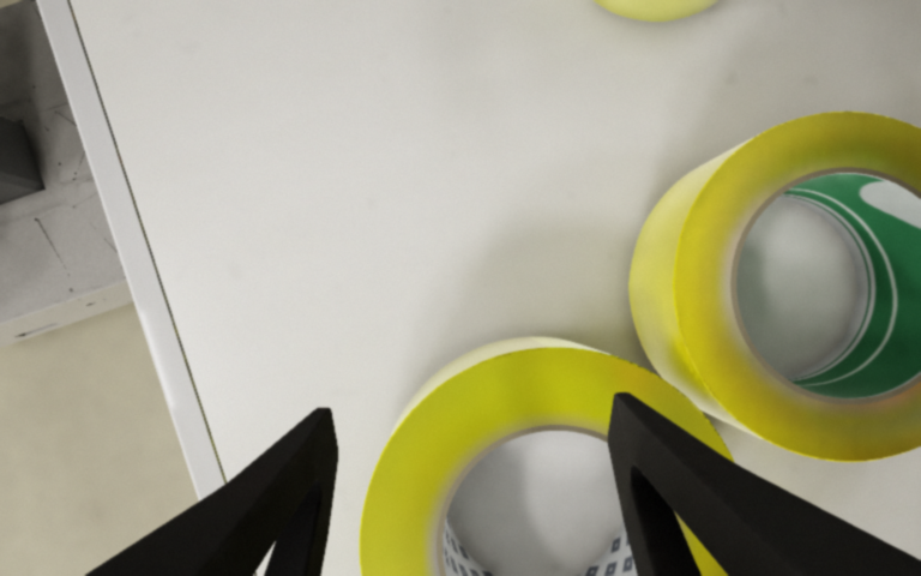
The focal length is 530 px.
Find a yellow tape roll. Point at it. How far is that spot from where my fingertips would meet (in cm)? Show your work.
Where the fingertips would meet: pixel (471, 423), depth ≈ 11.4 cm
Yellow tape roll: pixel (692, 237), depth ≈ 17.9 cm
Forward = object depth − fingertip depth = 17.9 − 11.4 = 6.5 cm
Right of the fingertips ≈ 7.6 cm
Down from the fingertips ≈ -4.7 cm
Total distance = √(forward² + right² + down²) = √(6.5² + 7.6² + (-4.7)²) = 11.0 cm
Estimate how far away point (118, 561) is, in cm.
6.1
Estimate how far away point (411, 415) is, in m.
0.177
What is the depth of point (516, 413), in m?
0.177
